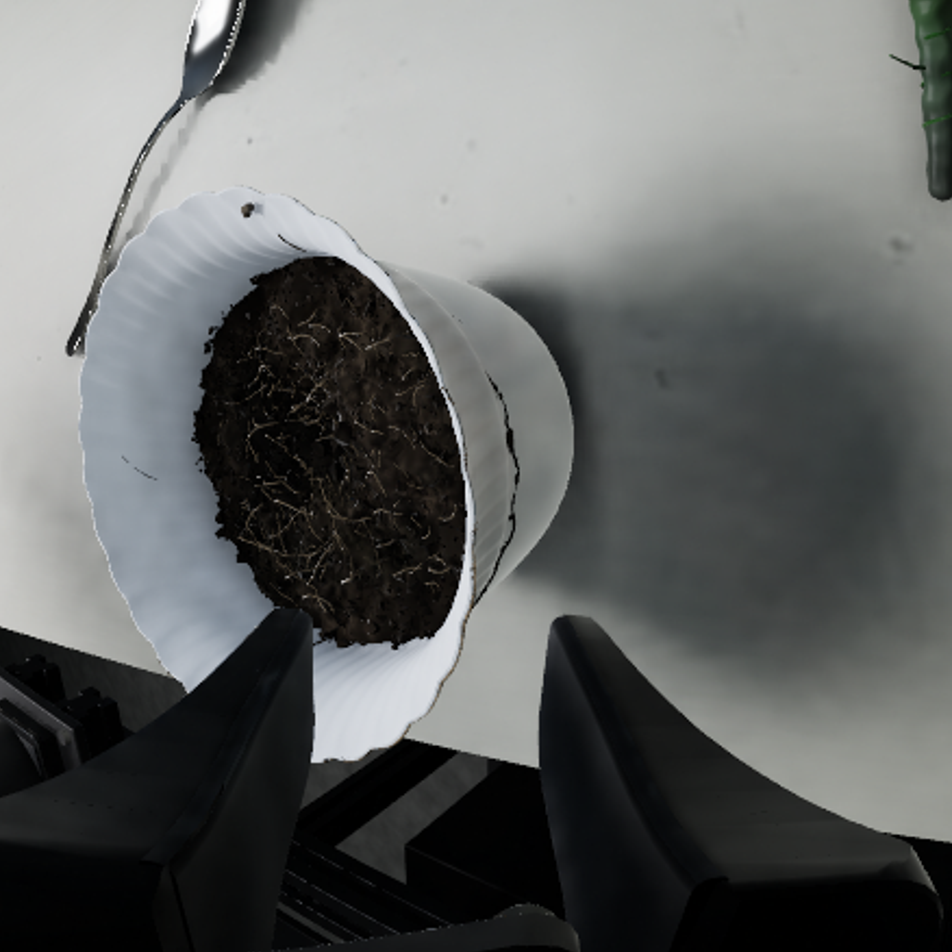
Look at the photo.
hand-frame displacement to the silver spoon ... left: 75 millimetres, up: 122 millimetres, forward: 194 millimetres
the white pot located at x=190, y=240 lateral offset from jaws ... left: 52 millimetres
the white pot approach-axis distance ahead of gripper ... 74 millimetres
sideways move to pixel x=585, y=577 ... right: 40 millimetres
